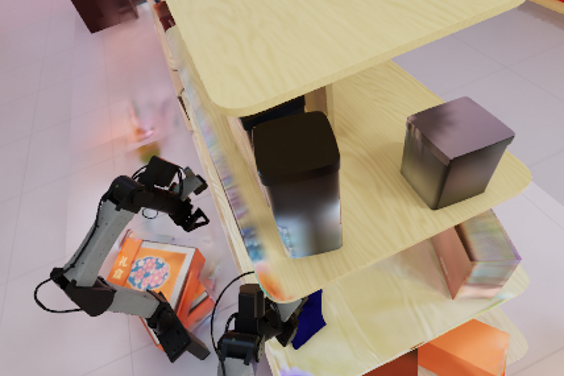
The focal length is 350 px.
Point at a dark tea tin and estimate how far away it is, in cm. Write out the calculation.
Position in the image: (316, 230)
Opposite edges: (275, 224), (341, 210)
Size in the image = sqrt((341 - 275)^2 + (224 - 210)^2) = 67 px
Real size: about 11.1 cm
Depth = focal length * real size / size in the image = 350 * 11.1 / 67 = 58.0 cm
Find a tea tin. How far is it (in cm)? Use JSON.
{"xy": [464, 184], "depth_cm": 63.4}
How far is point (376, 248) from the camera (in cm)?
65.5
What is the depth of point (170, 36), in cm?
138.4
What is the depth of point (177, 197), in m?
0.864
